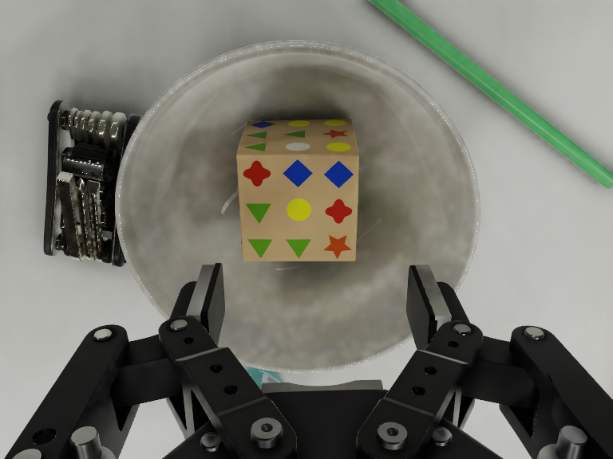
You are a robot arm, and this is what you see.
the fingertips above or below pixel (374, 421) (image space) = above
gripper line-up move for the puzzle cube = 14 mm to the left, 12 mm up
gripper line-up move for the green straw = 147 mm to the right, 12 mm up
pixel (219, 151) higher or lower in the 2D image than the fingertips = higher
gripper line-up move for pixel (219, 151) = 49 mm to the left, 22 mm up
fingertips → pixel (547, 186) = 173 mm
